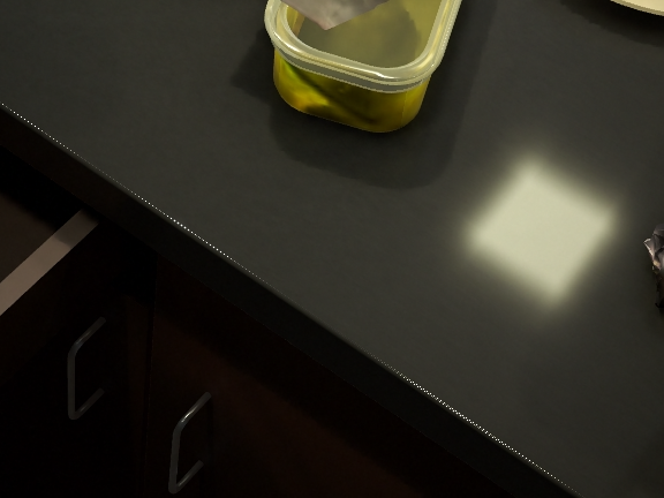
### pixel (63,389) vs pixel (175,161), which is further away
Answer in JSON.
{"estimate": "pixel (63,389)"}

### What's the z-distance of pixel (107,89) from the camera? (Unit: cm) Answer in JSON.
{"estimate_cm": 114.9}

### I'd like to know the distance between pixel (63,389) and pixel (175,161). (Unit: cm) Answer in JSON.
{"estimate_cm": 34.7}

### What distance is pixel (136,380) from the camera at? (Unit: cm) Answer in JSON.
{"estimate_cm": 132.3}

